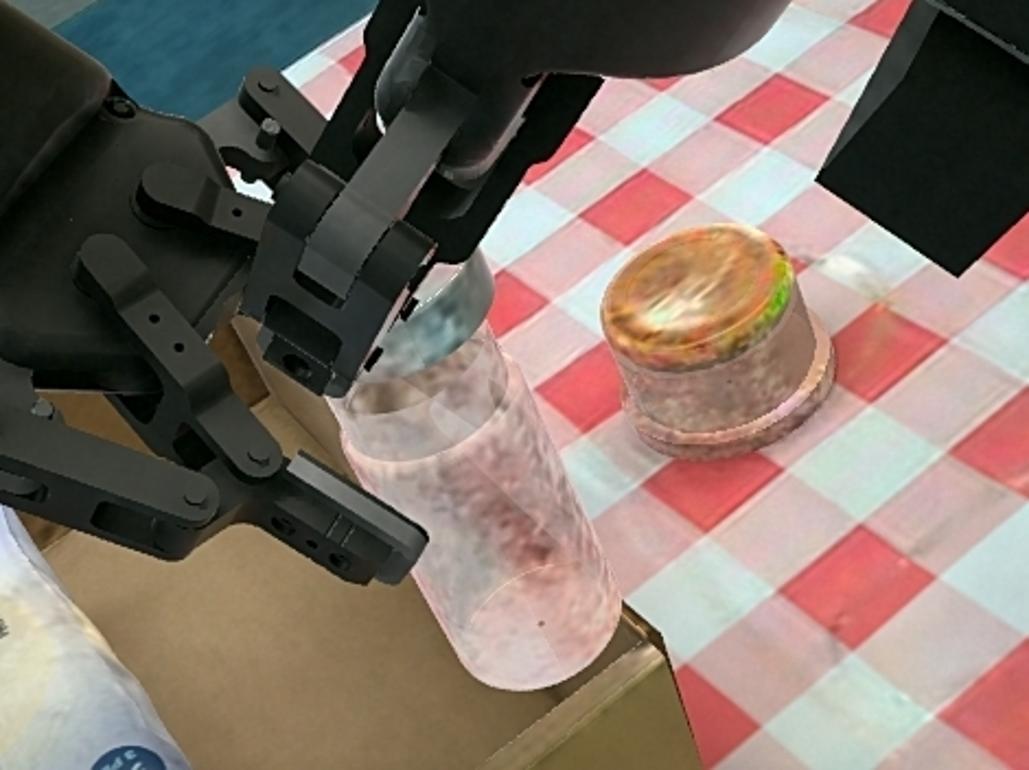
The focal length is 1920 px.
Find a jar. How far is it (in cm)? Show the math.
Pixel: (738, 421)
Endpoints: (630, 428), (831, 344)
Size in pixels = sqrt((831 - 630)^2 + (428 - 344)^2) = 218 px
Actual size ≈ 8.3 cm
Distance = focal length * actual size / size in pixels = 1920 * 8.3 / 218 = 73.1 cm
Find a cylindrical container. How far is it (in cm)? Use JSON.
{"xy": [550, 585], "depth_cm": 46.9}
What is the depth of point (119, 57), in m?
1.143
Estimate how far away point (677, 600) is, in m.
0.673
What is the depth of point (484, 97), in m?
0.300
